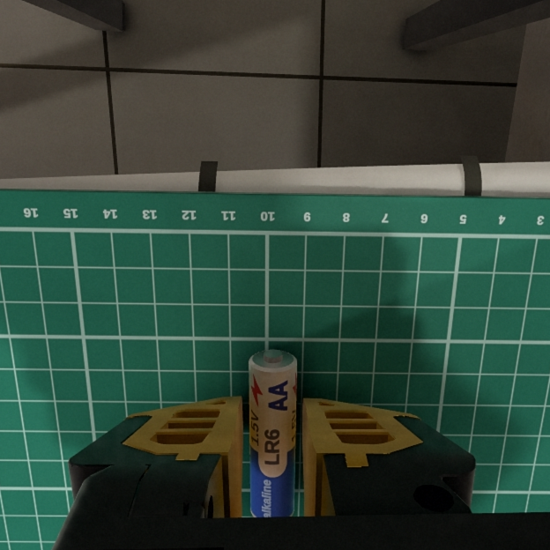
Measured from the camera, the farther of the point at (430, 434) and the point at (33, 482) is the point at (33, 482).
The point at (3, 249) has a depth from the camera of 14.3 centimeters.
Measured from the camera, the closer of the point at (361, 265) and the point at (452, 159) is the point at (361, 265).
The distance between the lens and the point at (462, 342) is 15.3 centimeters.
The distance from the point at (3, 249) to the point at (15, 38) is 84.3 centimeters.
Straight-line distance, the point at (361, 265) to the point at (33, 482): 11.7 centimeters.
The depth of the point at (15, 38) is 83.8 centimeters.
